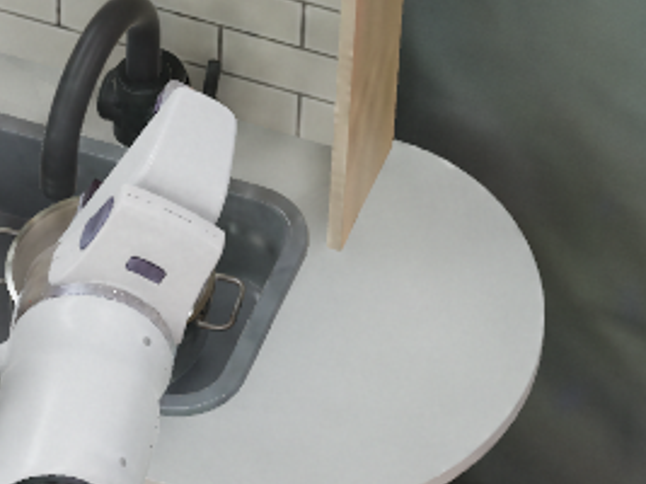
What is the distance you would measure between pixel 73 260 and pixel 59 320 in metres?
0.035

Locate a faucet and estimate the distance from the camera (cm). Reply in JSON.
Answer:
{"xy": [107, 22], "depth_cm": 325.8}

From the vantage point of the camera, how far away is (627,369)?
3.591m

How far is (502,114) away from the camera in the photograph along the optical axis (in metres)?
3.437

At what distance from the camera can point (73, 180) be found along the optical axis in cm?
327.1

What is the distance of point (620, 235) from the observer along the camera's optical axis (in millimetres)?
3479

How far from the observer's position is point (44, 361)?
3.028m

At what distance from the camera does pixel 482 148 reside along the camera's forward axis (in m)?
3.474

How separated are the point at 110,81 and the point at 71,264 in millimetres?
323

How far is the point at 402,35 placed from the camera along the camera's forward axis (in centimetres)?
342.0

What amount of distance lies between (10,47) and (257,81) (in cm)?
15.8

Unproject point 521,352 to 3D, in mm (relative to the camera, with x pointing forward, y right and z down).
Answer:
(3296, 113, 63)

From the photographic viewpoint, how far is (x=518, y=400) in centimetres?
327.2

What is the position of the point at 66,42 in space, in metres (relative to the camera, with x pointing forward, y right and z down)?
(3.415, -0.151, -0.118)
